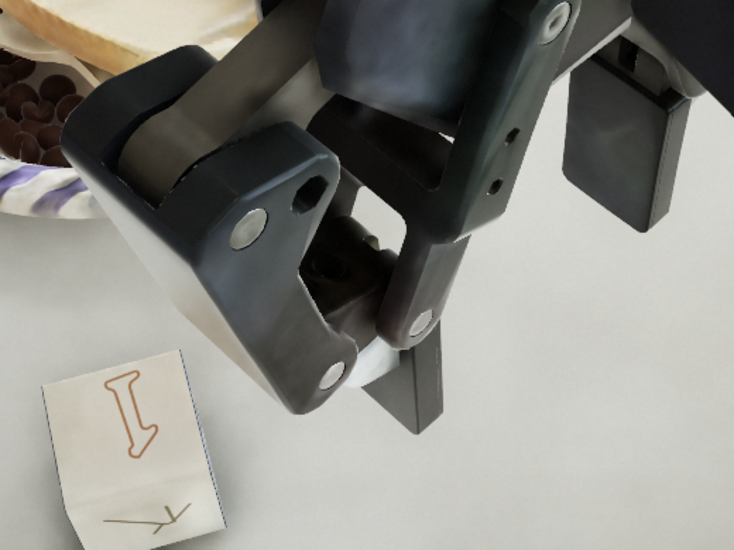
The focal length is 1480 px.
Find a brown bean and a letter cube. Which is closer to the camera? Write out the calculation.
Brown bean: pixel (4, 124), depth ≈ 37.7 cm
Letter cube: pixel (96, 428), depth ≈ 30.6 cm
Comparison: 30.6 < 37.7
Answer: letter cube
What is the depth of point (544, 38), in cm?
19.0
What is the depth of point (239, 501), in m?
0.329
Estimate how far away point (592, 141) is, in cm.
27.9
